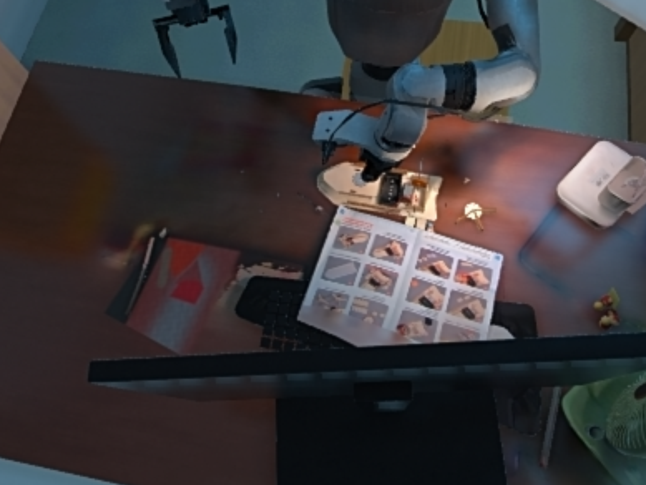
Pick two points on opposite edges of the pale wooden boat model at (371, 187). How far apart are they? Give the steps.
Real span ~ 21.0 cm
Opposite edges: (317, 178), (436, 198)
Span in pixels = sqrt((436 - 317)**2 + (198 - 178)**2) = 121 px
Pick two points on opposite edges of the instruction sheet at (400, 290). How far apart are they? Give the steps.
Real span ~ 28.4 cm
Opposite edges: (315, 266), (491, 317)
Span in pixels = sqrt((491 - 315)**2 + (317 - 266)**2) = 183 px
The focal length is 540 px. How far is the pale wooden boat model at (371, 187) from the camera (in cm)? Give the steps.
Depth = focal length * real span / span in pixels = 540 * 21.0 / 121 = 93.7 cm
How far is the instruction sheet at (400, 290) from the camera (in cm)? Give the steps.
Depth = focal length * real span / span in pixels = 540 * 28.4 / 183 = 83.8 cm
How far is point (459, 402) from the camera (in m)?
0.78
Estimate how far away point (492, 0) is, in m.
0.73
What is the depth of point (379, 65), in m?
1.02
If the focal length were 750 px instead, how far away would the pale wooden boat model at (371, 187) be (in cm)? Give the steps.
Depth = focal length * real span / span in pixels = 750 * 21.0 / 121 = 130.2 cm
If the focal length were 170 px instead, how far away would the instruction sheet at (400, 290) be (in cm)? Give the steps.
Depth = focal length * real span / span in pixels = 170 * 28.4 / 183 = 26.4 cm
